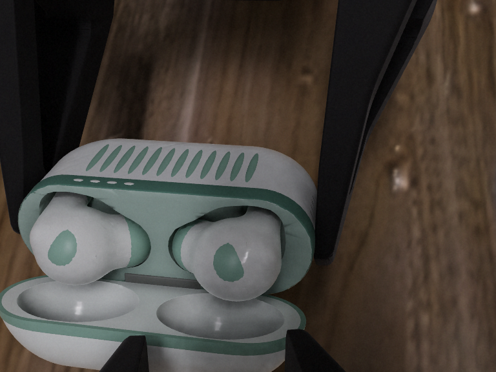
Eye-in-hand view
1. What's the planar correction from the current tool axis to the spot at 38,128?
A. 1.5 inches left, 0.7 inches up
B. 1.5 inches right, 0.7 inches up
A. 1.5 inches left, 0.7 inches up
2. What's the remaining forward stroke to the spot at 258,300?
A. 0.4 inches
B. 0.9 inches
B. 0.9 inches
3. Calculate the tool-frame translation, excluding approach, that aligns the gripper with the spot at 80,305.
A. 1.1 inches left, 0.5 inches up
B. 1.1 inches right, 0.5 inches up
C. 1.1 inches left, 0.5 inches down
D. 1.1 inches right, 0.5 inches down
C. 1.1 inches left, 0.5 inches down
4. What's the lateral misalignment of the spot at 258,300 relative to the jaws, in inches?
0.3 inches right
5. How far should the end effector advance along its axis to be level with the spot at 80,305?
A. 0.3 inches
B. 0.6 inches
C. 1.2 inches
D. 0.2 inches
C. 1.2 inches
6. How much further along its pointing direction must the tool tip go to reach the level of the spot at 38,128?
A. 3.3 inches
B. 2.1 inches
B. 2.1 inches
